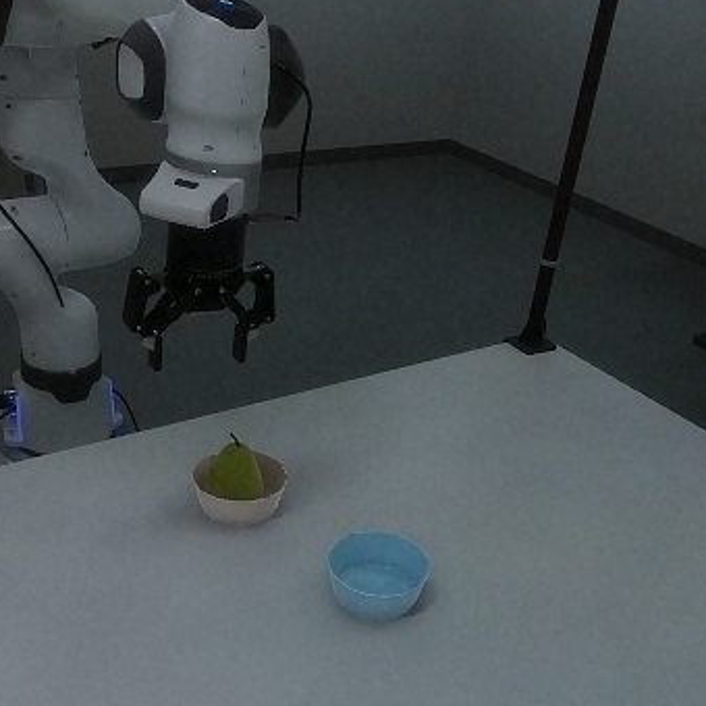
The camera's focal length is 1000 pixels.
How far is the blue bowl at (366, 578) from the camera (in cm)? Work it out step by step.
True size ≈ 11.6 cm
Edges: (330, 575), (429, 575)
Apparent size = 429 - 330 = 99 px
Depth = focal length · true size / apparent size = 1000 · 11.6 / 99 = 117.2 cm
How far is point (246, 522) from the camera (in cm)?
123.9
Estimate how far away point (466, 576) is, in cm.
121.0
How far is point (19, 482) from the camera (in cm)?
127.1
